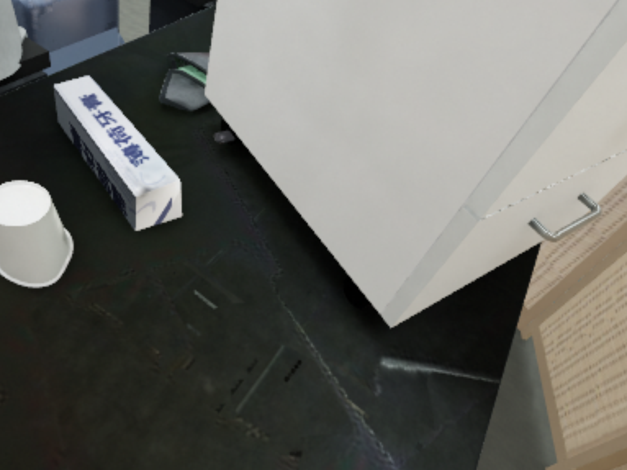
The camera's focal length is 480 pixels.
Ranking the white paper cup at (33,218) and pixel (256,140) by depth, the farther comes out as pixel (256,140).
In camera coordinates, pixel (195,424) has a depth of 0.414 metres.
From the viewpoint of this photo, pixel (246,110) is 0.566 metres away.
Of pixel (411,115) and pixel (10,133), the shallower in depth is pixel (411,115).
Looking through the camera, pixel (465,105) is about 0.342 metres away.
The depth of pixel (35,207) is 0.424 metres.
